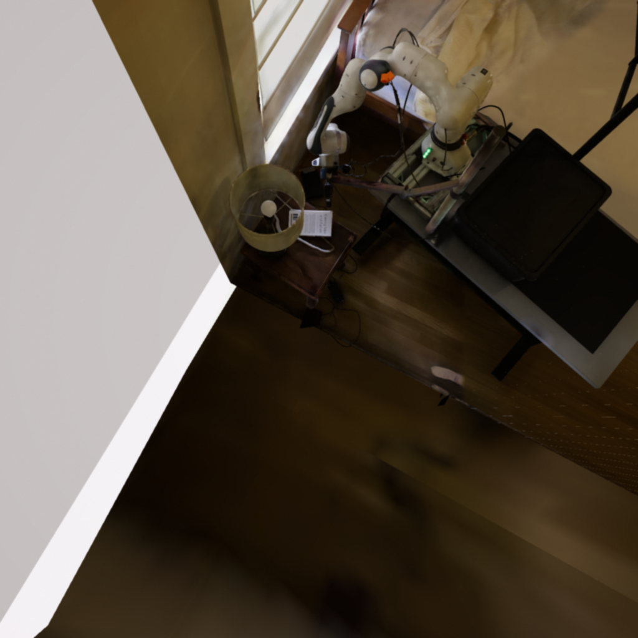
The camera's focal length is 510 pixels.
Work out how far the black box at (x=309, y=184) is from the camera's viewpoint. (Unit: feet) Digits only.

9.6

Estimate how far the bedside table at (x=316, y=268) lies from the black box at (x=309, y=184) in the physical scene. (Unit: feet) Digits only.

2.6

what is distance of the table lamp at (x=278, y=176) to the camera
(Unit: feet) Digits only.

6.5

